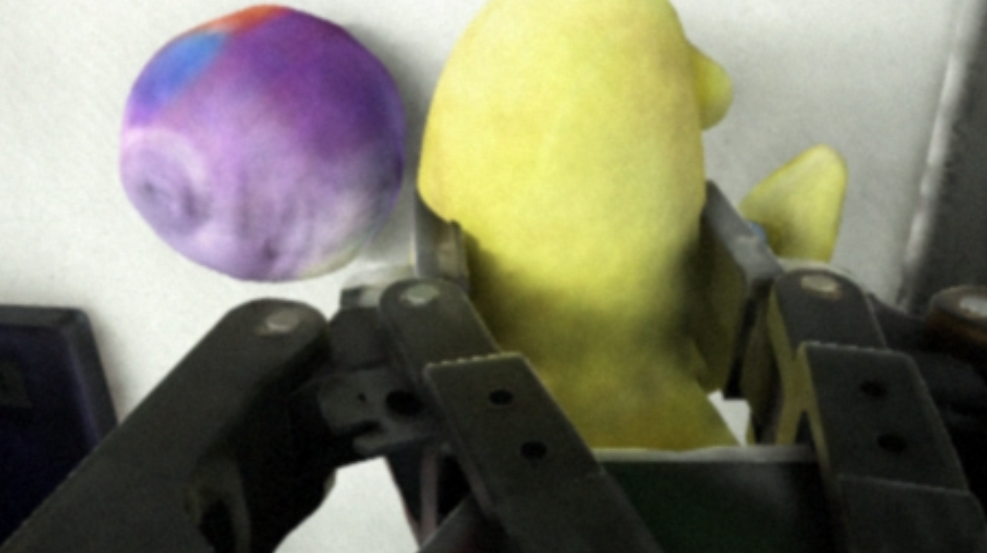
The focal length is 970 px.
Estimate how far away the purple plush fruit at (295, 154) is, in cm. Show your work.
Physical size ≈ 6.4 cm
Opposite edges: (131, 89), (396, 195)
Apparent size = √((396 − 131)² + (195 − 89)²) = 285 px
Depth = focal length × physical size / apparent size = 970 × 6.4 / 285 = 21.8 cm
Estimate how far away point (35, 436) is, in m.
0.330
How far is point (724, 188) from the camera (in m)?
0.238
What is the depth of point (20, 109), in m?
0.296
